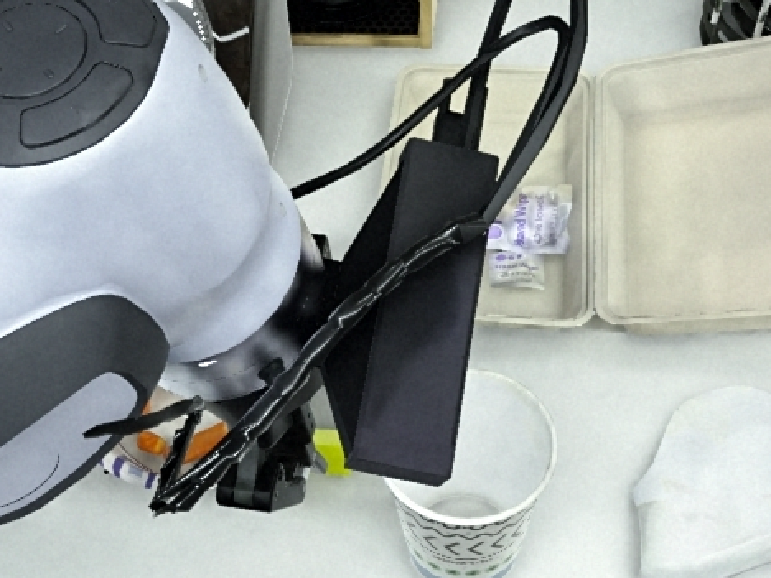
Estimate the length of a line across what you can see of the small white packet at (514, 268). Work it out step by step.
Real size ≈ 3.5 cm
Edges: (489, 268), (543, 270)
Size in the image = √((543 − 489)² + (270 − 268)²) = 54 px
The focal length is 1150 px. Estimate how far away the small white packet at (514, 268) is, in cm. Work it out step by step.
Distance = focal length × real size / size in the image = 1150 × 3.5 / 54 = 74.5 cm
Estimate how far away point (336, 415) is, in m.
0.443
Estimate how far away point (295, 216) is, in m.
0.412
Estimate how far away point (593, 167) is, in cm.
76.8
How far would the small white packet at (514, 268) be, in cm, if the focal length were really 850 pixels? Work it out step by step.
Distance = focal length × real size / size in the image = 850 × 3.5 / 54 = 55.1 cm
